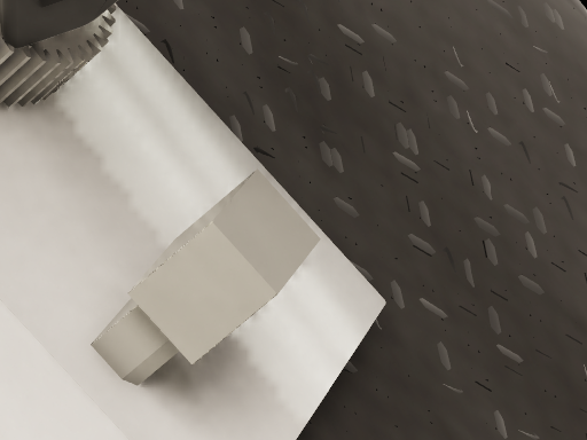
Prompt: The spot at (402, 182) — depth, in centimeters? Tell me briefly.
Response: Roughly 64.2 centimetres.

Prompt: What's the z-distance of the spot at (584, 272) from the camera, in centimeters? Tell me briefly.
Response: 67.0 centimetres from the camera.

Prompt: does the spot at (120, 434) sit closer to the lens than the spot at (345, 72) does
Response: Yes.

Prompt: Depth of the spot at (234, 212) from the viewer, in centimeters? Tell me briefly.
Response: Depth: 51.6 centimetres.

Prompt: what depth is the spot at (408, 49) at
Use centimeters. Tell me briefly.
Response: Estimated at 67.4 centimetres.

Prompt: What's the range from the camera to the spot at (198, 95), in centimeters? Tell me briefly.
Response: Close to 59.2 centimetres.

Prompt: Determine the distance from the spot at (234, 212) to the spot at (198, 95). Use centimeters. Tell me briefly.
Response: Around 7.8 centimetres.

